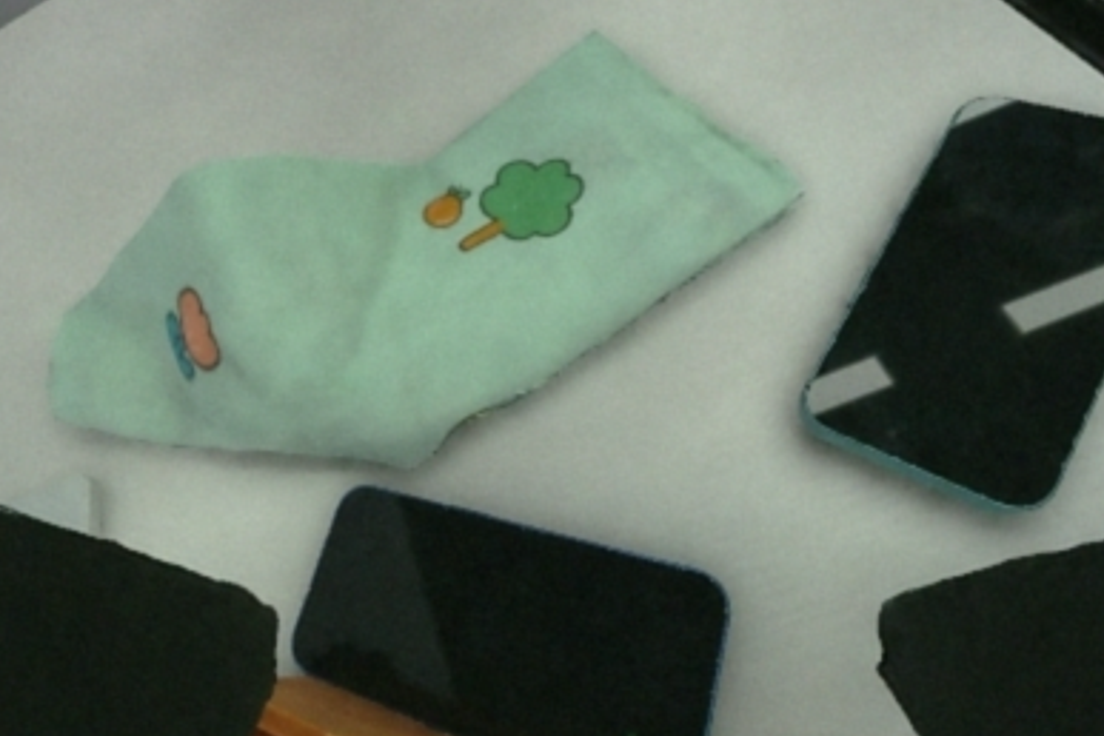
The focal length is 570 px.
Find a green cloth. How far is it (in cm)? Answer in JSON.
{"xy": [369, 295], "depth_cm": 25.6}
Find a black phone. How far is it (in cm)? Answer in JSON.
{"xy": [1014, 283], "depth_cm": 18.4}
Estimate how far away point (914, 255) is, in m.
0.196
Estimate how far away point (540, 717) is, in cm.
17.9
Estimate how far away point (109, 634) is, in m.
0.051
